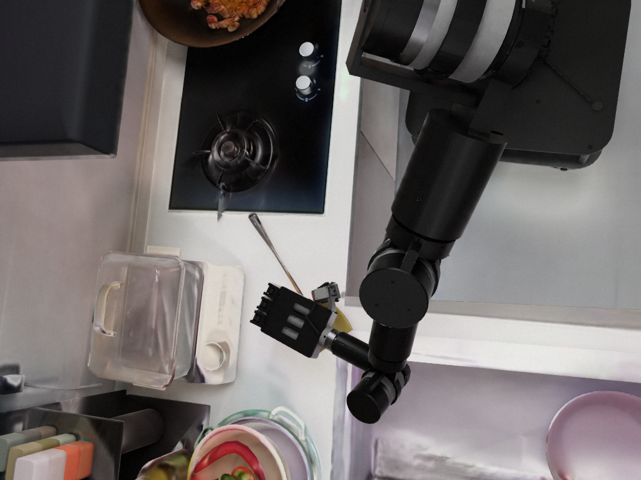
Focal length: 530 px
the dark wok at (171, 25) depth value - 136 cm
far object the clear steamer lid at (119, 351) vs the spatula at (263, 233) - the spatula
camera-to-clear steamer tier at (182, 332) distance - 118 cm
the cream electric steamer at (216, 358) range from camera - 126 cm
